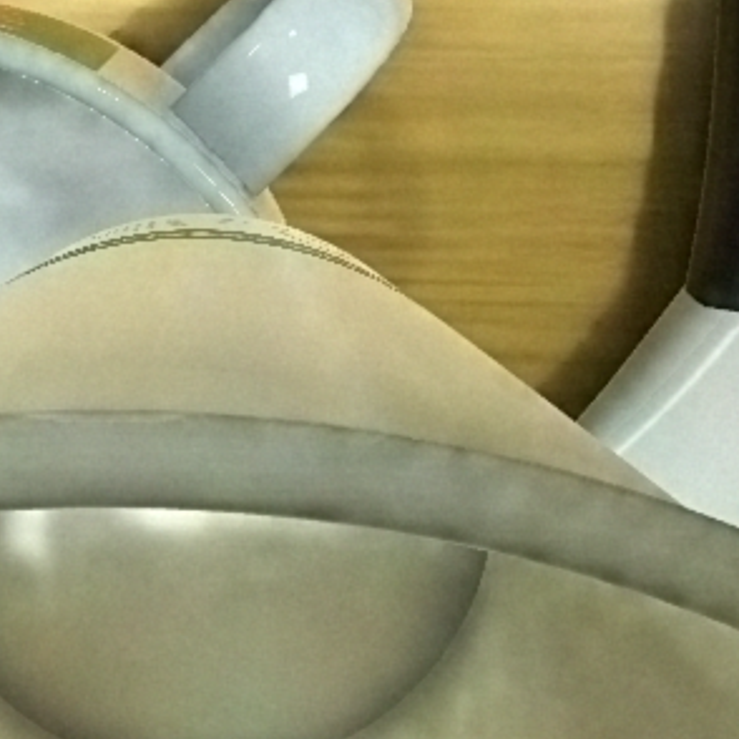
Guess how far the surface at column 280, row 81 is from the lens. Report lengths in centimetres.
~16.6 cm
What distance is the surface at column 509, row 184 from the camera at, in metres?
~0.253 m
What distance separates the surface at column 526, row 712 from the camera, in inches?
~5.0 in
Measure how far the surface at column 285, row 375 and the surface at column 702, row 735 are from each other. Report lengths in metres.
~0.059 m
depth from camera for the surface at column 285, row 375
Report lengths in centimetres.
~4.9 cm
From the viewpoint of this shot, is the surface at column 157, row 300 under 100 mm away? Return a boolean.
true
